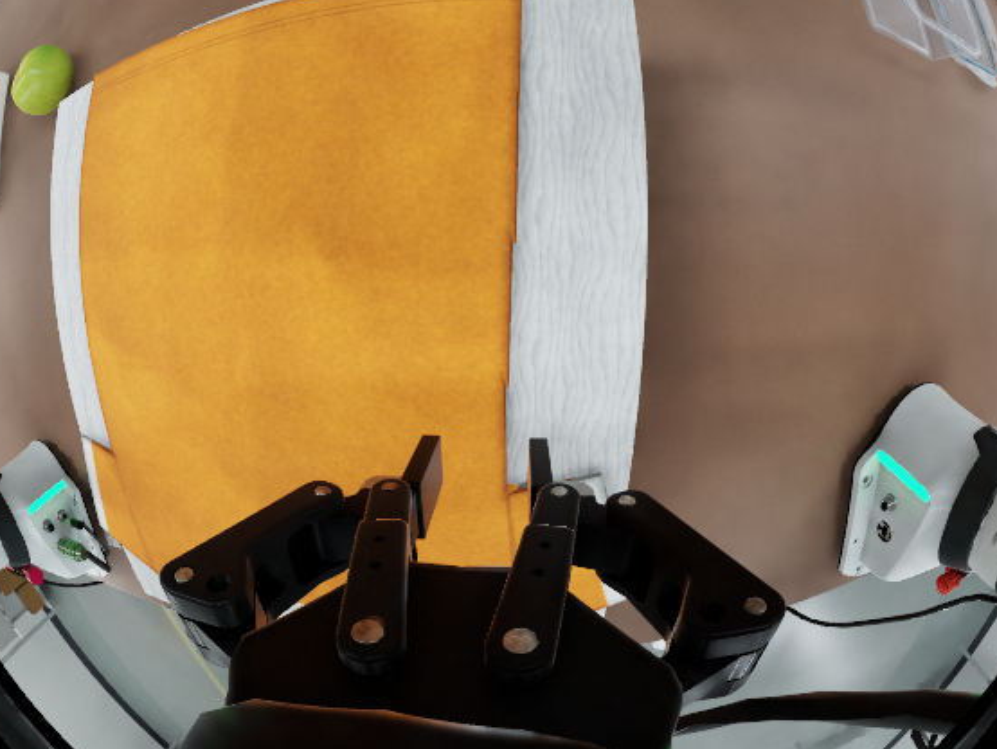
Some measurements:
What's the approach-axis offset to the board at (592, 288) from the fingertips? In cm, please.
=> 4.5 cm
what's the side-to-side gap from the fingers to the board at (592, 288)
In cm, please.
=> 4.7 cm to the right
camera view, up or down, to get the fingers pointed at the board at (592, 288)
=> up
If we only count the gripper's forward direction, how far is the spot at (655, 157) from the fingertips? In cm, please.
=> 14.2 cm
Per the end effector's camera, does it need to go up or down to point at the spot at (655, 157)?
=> up
